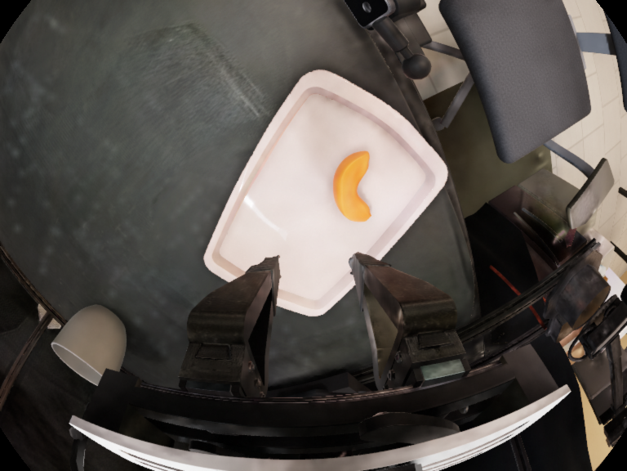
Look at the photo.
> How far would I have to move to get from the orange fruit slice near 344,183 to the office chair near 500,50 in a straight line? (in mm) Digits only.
580
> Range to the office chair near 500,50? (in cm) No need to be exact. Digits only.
35
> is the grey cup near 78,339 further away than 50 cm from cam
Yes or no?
No.
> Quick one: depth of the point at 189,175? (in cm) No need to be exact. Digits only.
20
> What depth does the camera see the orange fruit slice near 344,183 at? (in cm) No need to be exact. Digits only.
19
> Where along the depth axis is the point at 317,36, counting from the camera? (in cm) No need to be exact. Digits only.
15
